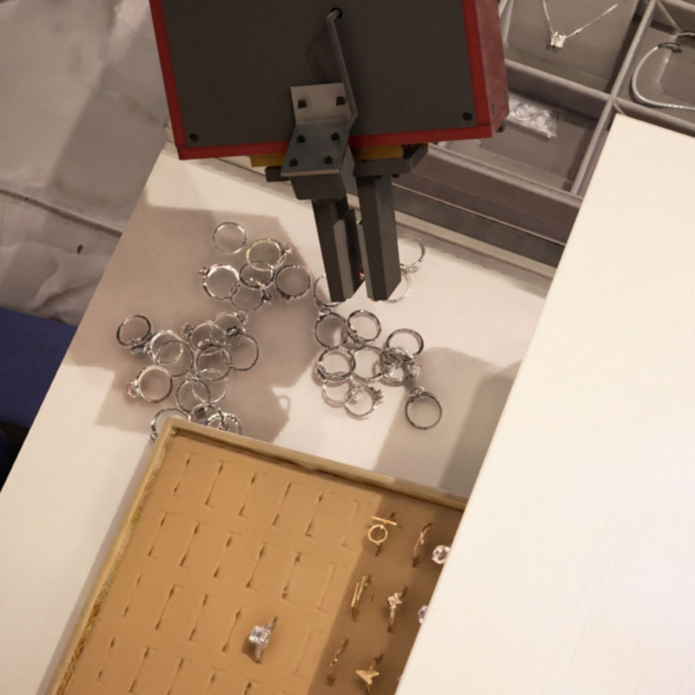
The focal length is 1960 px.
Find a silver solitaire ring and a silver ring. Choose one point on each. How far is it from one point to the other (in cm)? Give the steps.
Silver solitaire ring: pixel (283, 248), depth ≈ 109.0 cm
Silver ring: pixel (134, 390), depth ≈ 106.0 cm
Gap in the image plane ≈ 11.2 cm
Depth gap = 109.0 − 106.0 = 3.0 cm
Total distance = √(gap in the image plane² + depth gap²) = √(11.2² + 3.0²) = 11.6 cm
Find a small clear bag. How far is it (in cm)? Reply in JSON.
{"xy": [520, 114], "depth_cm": 105.9}
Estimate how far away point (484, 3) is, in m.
0.857
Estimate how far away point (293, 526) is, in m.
0.995
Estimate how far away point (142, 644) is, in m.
0.994
